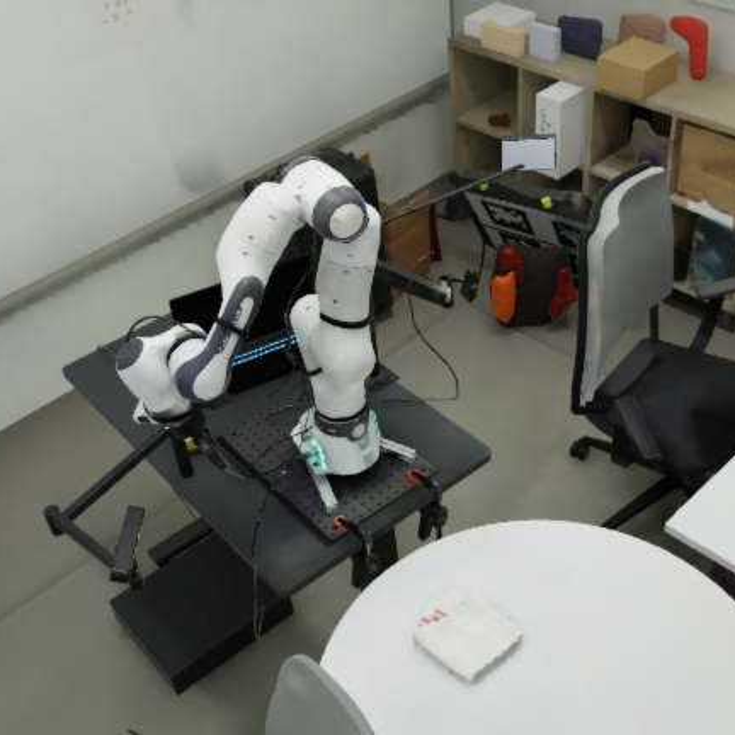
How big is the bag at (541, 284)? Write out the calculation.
True size ≈ 30.8 cm
Edge pixels: (490, 284), (573, 284)
Size in the image = 573 - 490 = 83 px
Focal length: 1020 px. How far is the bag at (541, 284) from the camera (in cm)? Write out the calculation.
Depth = focal length × true size / size in the image = 1020 × 30.8 / 83 = 378.5 cm
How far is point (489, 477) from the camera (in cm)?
341.7
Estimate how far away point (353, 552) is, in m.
2.20
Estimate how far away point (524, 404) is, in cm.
368.0
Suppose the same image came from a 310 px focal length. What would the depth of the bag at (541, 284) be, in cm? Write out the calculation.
Depth = focal length × true size / size in the image = 310 × 30.8 / 83 = 115.0 cm
